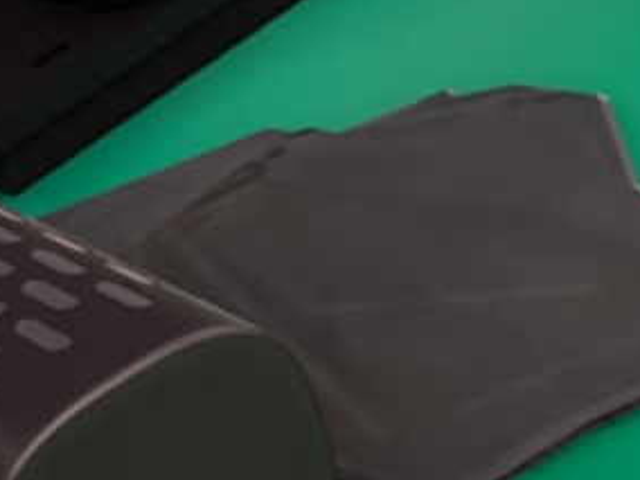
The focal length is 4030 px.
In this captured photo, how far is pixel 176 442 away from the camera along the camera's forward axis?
932 millimetres

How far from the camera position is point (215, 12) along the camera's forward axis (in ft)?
4.047

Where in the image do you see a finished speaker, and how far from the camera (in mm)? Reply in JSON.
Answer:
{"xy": [16, 390], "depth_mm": 922}

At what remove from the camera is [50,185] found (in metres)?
1.194

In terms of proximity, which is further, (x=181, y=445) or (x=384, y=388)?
(x=384, y=388)

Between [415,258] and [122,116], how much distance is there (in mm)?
154

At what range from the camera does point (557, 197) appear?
110.5 cm

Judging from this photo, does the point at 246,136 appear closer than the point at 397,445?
No

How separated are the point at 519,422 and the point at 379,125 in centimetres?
17.2

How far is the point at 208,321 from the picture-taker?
3.066ft

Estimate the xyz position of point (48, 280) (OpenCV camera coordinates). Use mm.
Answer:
(-65, 10, 962)

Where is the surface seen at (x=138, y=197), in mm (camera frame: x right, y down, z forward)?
(-53, -12, 1169)

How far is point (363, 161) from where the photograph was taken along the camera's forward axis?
3.769 feet

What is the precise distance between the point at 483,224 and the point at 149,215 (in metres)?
0.109

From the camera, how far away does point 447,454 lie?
1011 mm

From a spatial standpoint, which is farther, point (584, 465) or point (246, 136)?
point (246, 136)

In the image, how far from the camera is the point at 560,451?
101.0 cm

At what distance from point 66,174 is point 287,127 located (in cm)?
6.8
